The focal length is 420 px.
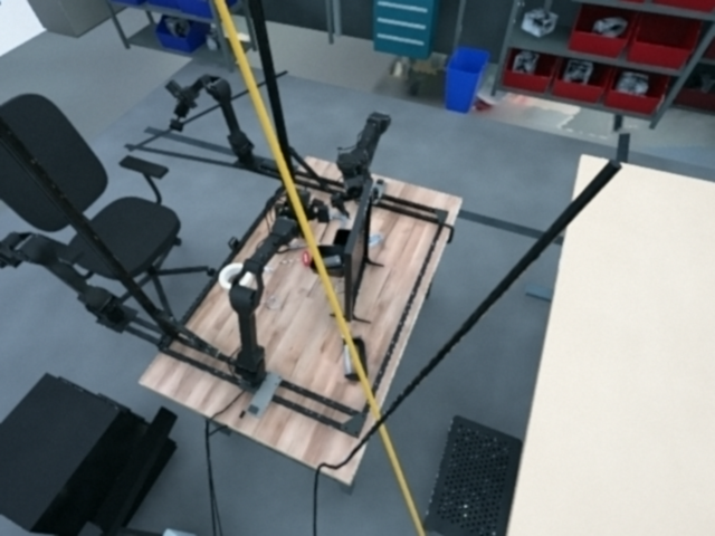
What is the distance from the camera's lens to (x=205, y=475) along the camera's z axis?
1.921m

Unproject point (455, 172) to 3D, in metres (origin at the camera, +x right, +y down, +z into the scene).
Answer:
(0.713, -0.697, 3.062)

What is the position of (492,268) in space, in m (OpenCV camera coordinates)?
(0.819, 0.003, 2.554)

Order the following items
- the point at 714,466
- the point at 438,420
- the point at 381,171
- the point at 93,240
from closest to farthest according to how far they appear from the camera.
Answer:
the point at 93,240 → the point at 714,466 → the point at 438,420 → the point at 381,171

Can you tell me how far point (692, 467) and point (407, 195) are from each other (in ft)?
4.444

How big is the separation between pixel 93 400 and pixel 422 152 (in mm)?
2607

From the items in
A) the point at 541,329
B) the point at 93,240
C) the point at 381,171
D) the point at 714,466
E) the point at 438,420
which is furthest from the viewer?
the point at 381,171

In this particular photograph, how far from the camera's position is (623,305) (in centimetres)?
154.8

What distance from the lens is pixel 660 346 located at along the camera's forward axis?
1449 mm

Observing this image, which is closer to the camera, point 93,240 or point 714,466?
point 93,240

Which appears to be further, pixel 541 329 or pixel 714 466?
pixel 541 329

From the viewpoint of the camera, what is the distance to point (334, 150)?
10.647ft

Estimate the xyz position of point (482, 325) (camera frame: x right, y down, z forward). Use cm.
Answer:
(69.2, 32.0, 233.0)

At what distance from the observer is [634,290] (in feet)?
5.194

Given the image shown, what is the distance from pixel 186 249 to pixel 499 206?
82.76 inches

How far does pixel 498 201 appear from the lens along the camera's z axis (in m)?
2.880

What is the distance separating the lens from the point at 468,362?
2206 millimetres

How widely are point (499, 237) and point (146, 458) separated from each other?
2.239 m

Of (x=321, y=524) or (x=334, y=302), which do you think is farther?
(x=321, y=524)

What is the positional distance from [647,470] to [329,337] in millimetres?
1042

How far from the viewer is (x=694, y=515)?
1157mm

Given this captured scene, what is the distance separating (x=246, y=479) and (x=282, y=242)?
1266mm

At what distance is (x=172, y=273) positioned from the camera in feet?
8.078
